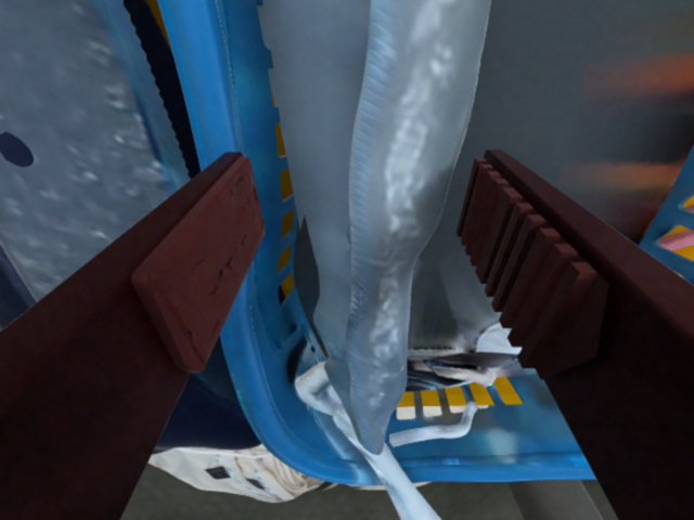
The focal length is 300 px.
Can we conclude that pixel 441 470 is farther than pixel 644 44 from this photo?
Yes

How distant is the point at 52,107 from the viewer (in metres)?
0.10

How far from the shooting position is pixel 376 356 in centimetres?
9.3

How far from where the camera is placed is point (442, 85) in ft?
0.20

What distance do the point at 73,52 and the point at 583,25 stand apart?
0.17 meters

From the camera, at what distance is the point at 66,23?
0.294 ft

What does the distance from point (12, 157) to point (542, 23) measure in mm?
192

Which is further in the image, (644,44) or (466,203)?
(644,44)

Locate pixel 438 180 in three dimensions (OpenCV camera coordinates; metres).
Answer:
(0.023, -0.020, 0.075)

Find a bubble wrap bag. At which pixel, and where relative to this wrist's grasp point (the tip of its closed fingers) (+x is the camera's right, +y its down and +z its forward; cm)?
[383,70], offset (0.4, -2.3, -1.4)

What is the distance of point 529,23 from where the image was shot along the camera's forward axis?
101 mm

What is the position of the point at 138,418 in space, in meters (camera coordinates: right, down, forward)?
(-0.026, 0.020, 0.037)

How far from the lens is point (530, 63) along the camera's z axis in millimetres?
105

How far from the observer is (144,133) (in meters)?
0.10

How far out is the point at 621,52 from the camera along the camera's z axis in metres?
0.10

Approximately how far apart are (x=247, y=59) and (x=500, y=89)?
8.9 centimetres

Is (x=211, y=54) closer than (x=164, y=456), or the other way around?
(x=211, y=54)

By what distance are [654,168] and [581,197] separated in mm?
27
